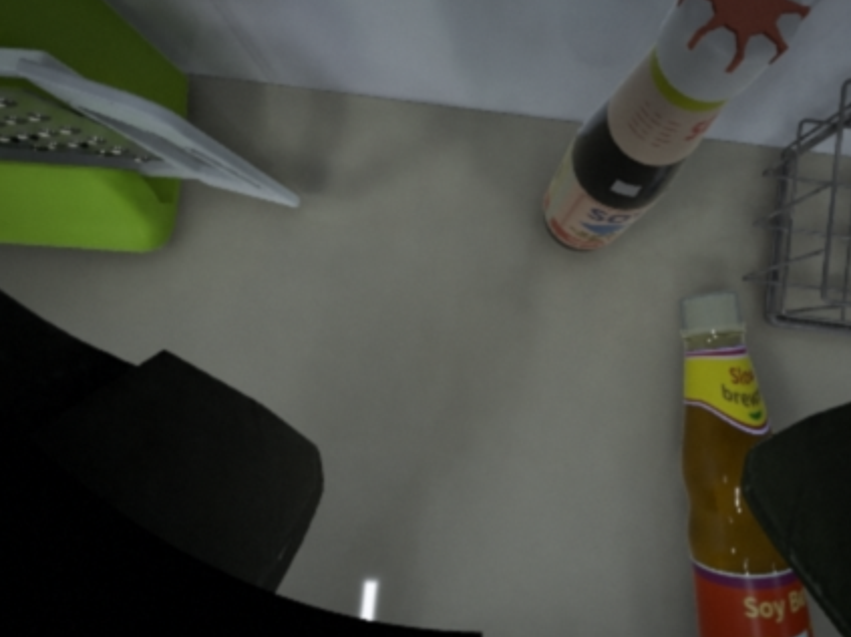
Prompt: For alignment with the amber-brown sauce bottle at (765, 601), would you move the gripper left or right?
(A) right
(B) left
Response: A

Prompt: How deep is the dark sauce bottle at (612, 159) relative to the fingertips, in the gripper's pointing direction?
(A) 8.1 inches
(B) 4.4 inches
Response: B

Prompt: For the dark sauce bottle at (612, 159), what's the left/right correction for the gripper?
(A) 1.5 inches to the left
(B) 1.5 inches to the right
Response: B

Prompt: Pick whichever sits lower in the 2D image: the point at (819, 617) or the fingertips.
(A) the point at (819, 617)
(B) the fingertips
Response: A

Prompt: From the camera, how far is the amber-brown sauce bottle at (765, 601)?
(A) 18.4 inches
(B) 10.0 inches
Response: B

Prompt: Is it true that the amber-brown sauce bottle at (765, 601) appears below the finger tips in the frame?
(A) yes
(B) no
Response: A

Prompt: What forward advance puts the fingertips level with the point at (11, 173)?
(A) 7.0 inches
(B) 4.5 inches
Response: A

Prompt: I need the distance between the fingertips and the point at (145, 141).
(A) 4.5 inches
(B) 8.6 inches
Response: B

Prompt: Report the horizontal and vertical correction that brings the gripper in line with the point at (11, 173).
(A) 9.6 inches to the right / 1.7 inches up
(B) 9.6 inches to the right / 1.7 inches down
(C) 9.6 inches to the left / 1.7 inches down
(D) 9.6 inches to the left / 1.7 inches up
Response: D

